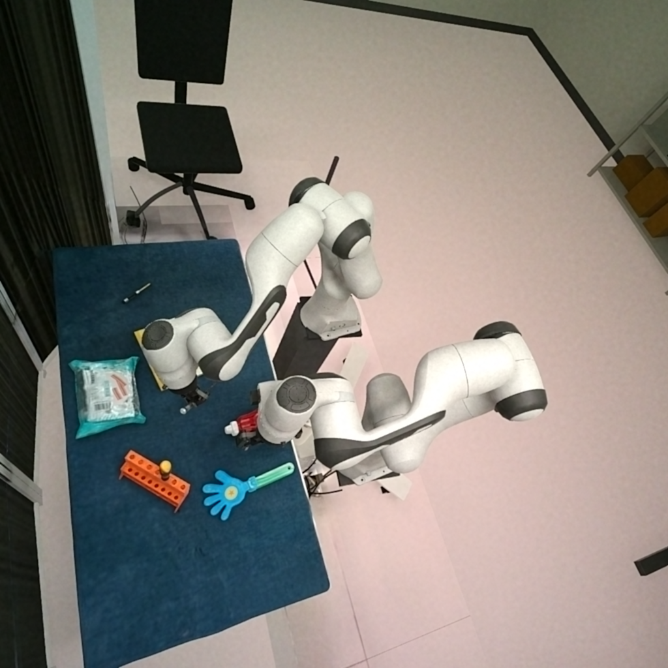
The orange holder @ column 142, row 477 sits 1.27 m from the camera.
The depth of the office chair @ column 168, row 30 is 2.08 m.
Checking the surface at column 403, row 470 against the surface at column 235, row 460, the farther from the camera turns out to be the surface at column 235, row 460.
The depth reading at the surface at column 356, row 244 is 1.06 m.
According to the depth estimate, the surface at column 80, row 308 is 1.47 m from the camera.
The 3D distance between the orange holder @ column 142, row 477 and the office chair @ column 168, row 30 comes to 1.90 m.
